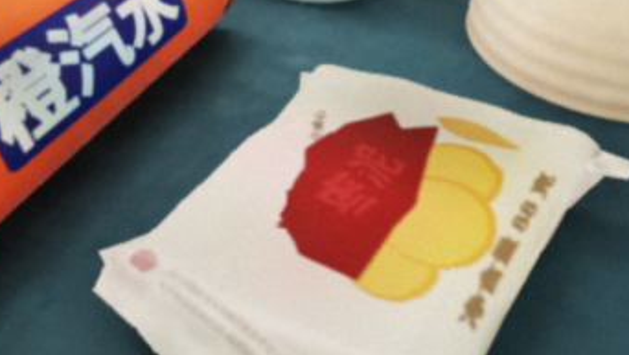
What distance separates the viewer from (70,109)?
16.4 centimetres

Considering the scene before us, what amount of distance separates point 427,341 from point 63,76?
0.113 metres

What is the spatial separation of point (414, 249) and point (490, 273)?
0.016 meters

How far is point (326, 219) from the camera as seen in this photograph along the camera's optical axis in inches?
5.10

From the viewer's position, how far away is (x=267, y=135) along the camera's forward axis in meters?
0.149

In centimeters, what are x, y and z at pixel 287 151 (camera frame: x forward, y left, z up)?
(14.5, 0.6, 0.6)

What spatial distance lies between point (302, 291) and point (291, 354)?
0.039ft

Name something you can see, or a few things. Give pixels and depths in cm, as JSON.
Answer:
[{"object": "white packet", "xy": [372, 352], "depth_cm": 10.7}]

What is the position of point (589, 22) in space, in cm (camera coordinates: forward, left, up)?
(17.9, -8.7, 4.9)

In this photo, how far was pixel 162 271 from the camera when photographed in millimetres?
124

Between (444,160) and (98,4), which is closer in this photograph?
(444,160)

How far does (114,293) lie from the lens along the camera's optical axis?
0.432ft

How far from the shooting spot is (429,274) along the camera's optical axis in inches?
4.62

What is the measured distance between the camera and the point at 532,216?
12.6 centimetres

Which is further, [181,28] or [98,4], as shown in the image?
[181,28]

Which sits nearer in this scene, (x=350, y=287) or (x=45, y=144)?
(x=350, y=287)

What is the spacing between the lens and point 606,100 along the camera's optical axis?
186mm
